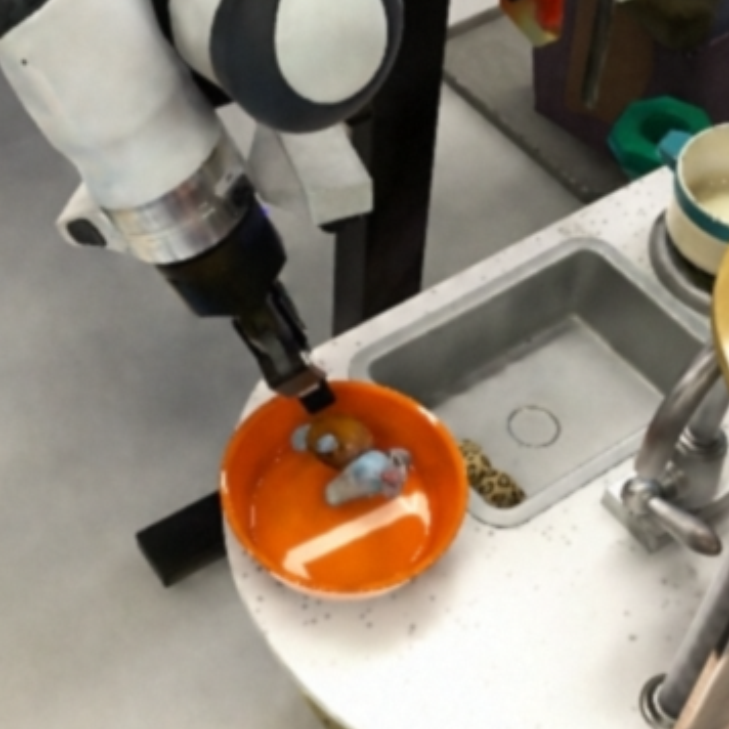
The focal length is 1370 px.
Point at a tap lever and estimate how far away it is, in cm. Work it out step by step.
Position in the image: (701, 537)
Endpoints: (629, 479), (716, 534)
Span in pixels = sqrt((716 - 629)**2 + (534 - 479)**2) = 103 px
Real span ~ 6.6 cm
Distance = focal length * real span / span in pixels = 1370 * 6.6 / 103 = 87.8 cm
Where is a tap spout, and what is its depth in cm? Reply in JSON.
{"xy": [703, 390], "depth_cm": 76.5}
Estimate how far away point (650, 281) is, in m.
1.066
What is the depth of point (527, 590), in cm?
89.8
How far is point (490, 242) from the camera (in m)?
1.888
